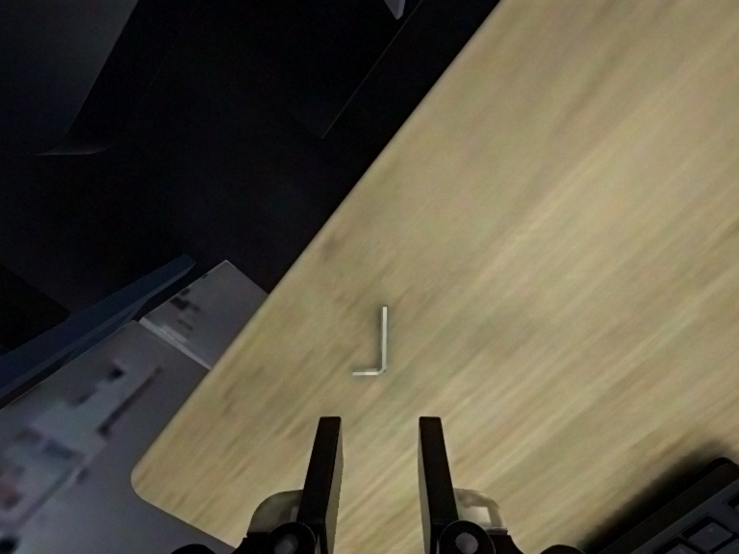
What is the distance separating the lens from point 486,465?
18.8 cm

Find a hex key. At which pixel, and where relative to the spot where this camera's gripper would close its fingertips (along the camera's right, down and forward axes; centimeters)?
(386, 333), offset (0.4, -3.0, 3.8)

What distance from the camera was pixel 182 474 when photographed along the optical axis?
7.86 inches

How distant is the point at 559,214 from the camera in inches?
5.65

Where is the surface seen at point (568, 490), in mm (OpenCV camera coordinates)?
(109, 116, 191)

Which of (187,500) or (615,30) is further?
(187,500)

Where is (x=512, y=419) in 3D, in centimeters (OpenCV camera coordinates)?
(7.3, 7.2, 17.8)

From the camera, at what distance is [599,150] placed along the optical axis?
13.5 centimetres

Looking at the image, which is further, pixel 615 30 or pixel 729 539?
pixel 729 539

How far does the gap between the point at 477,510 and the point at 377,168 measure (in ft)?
0.38

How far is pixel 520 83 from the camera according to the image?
129mm

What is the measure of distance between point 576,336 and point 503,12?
13.4 cm

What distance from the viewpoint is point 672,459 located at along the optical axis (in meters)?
0.18

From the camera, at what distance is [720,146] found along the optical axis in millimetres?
132

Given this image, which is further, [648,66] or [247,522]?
[247,522]

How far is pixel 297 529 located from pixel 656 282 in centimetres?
16.7

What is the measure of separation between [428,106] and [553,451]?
0.18 meters

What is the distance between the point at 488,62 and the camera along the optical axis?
12.8 centimetres
